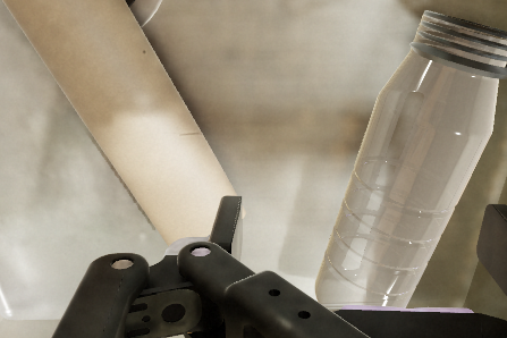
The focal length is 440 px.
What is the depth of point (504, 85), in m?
0.29
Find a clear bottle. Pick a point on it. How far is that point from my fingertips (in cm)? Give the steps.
Where the fingertips would meet: pixel (356, 208), depth ≈ 17.3 cm
Clear bottle: pixel (394, 166), depth ≈ 24.6 cm
Forward = object depth - fingertip depth = 24.6 - 17.3 = 7.3 cm
Right of the fingertips ≈ 3.3 cm
Down from the fingertips ≈ -2.2 cm
Distance = √(forward² + right² + down²) = √(7.3² + 3.3² + (-2.2)²) = 8.3 cm
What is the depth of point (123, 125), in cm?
24.8
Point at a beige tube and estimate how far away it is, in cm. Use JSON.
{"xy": [103, 64], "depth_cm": 23.0}
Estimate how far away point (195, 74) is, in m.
0.27
